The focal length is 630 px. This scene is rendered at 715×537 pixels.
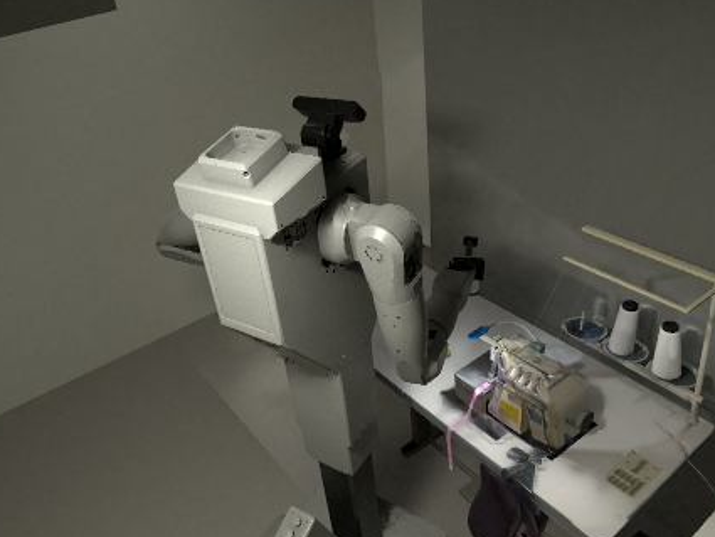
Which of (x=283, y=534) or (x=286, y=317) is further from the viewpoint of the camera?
(x=283, y=534)

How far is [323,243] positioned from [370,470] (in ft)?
2.906

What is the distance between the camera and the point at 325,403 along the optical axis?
1.645m

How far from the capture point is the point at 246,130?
1.252 metres

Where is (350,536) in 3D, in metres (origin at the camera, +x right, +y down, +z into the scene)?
(-0.022, 0.848, 1.985)

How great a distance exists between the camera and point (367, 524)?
1.982 metres

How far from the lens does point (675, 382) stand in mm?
1840

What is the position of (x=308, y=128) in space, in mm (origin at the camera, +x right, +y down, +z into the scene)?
(-108, -307, 1399)

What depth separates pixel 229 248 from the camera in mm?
1247

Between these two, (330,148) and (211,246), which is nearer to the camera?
(211,246)

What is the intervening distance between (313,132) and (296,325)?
424mm

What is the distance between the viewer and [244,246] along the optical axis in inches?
47.95

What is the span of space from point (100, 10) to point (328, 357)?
1102 millimetres

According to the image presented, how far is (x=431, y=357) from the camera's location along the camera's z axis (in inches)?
62.00

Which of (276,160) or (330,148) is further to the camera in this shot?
(330,148)

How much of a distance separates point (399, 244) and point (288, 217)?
0.239 meters

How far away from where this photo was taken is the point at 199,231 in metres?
1.272
